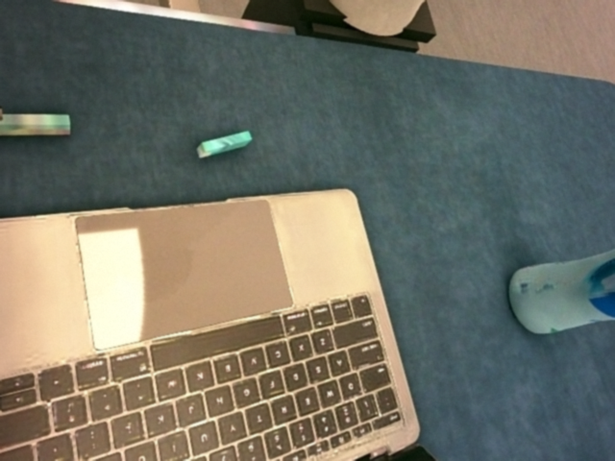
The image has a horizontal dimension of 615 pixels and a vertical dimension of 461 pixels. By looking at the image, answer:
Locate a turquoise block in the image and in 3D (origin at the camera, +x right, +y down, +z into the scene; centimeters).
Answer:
(217, 148), at (-6.9, -6.3, 34.7)

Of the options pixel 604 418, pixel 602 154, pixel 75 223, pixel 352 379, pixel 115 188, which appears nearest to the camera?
pixel 75 223

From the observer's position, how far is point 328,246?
37.0cm

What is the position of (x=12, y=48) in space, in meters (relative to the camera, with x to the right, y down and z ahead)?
(-0.205, -0.126, 0.315)

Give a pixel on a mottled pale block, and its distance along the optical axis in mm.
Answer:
(12, 126), 289 mm

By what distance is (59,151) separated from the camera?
1.015 feet

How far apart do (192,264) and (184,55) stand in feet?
0.592

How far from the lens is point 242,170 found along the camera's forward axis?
0.369 meters

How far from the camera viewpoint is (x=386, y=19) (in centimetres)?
46.3

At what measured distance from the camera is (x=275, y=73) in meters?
0.413

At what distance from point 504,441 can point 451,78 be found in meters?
0.386

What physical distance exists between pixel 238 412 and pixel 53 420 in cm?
10.9

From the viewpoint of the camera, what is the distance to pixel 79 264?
0.284 metres

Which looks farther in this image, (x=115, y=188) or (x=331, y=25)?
(x=331, y=25)

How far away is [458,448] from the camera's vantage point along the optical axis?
0.385 m

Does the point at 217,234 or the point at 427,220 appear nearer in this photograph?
the point at 217,234

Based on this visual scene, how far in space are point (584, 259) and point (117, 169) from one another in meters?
0.407

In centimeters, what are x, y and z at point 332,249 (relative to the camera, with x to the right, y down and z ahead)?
(2.0, 1.5, 37.1)

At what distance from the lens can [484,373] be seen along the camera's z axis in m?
0.422
